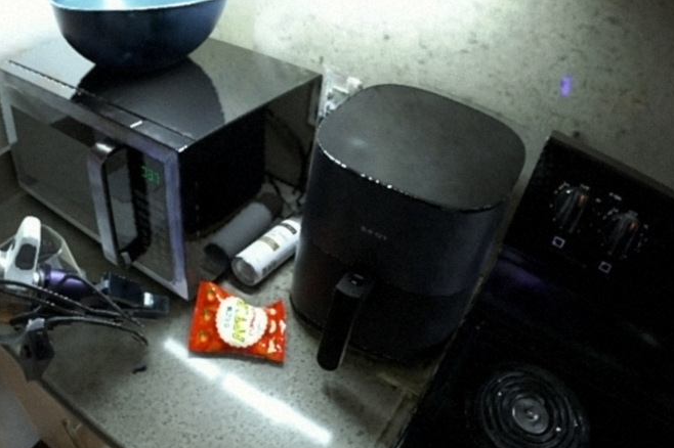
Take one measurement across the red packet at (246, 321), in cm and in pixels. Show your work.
Real size ≈ 13.2 cm
Endpoints: (193, 315), (284, 326)
Size in pixels = √((284 - 193)² + (326 - 315)²) = 92 px
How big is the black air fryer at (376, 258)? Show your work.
Real size ≈ 41.8 cm
Endpoints: (333, 371), (441, 95)
Size in pixels = √((441 - 333)² + (371 - 95)²) = 296 px
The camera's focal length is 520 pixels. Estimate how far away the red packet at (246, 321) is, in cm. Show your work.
Distance from the camera = focal length · real size / size in pixels = 520 · 13.2 / 92 = 74.6 cm
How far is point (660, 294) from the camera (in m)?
0.619
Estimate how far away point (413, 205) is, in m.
0.564
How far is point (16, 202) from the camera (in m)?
0.852
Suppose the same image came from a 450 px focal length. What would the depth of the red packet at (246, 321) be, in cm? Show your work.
Distance from the camera = focal length · real size / size in pixels = 450 · 13.2 / 92 = 64.6 cm
